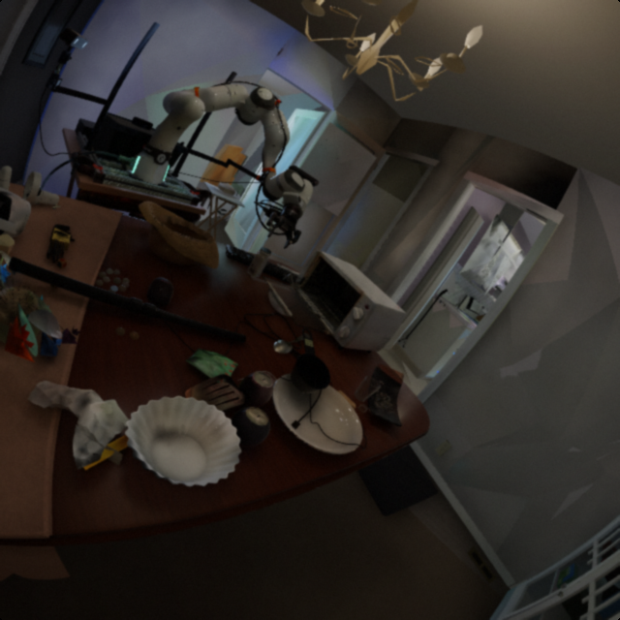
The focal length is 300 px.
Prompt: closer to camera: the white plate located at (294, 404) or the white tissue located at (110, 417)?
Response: Should be the white tissue.

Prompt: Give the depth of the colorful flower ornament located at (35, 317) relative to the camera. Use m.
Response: About 0.27 meters.

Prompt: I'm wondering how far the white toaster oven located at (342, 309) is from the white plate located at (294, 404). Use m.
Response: Estimated: 0.69 meters.

